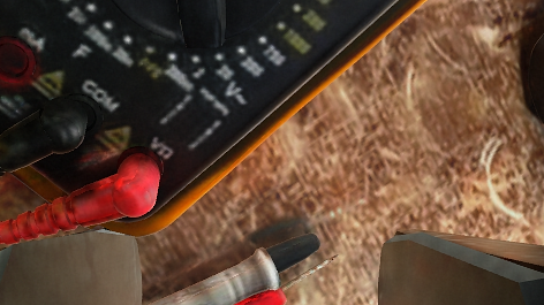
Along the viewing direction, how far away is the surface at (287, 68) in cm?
18.4

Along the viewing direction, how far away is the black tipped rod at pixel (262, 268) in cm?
23.2

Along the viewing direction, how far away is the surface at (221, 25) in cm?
17.6

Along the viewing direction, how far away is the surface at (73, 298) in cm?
7.5

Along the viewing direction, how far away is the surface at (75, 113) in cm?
18.3

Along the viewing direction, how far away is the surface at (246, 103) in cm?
18.8

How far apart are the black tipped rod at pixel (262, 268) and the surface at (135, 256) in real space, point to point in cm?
12.4

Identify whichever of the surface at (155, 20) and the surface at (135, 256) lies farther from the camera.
surface at (155, 20)

